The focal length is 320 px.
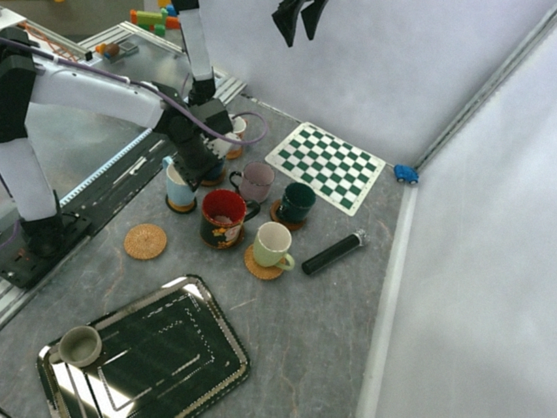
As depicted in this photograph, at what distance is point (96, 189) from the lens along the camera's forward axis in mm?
815

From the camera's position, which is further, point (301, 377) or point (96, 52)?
point (96, 52)

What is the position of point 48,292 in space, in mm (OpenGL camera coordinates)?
(-485, -177, -645)

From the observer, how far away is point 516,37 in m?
0.88

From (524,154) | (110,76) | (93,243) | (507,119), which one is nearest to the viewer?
(110,76)

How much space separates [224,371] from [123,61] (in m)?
1.11

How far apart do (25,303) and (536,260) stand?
92.3 centimetres

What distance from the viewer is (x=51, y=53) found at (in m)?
0.41

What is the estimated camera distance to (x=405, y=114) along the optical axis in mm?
1123

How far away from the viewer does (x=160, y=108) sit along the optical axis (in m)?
0.51

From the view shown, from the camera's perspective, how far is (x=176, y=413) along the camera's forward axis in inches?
23.21

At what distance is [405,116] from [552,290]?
797 mm

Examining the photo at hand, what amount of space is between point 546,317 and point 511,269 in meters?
0.12

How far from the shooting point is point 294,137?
1.16m

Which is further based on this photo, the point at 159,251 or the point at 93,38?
the point at 93,38

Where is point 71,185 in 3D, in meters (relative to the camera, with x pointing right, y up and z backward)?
(-0.541, 0.062, -0.802)

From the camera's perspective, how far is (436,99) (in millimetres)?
1054
